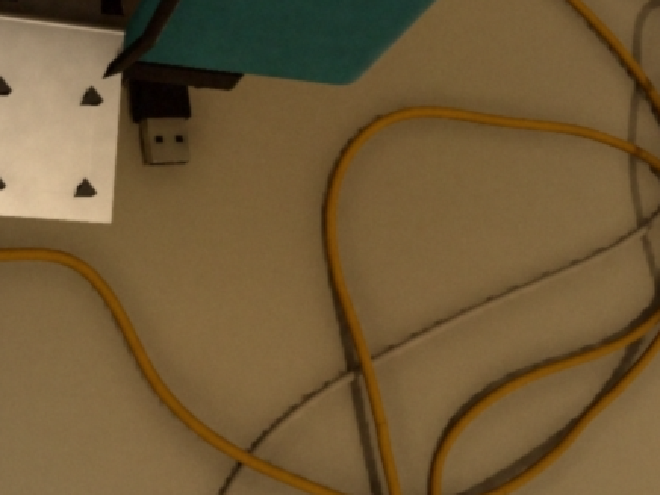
lens-to-spot at <91, 118> distance	7.7 inches
farther of the white cable near <451, 320> and the spot at <245, 15>	the white cable near <451, 320>
range to the yellow cable near <459, 426>	13.5 inches
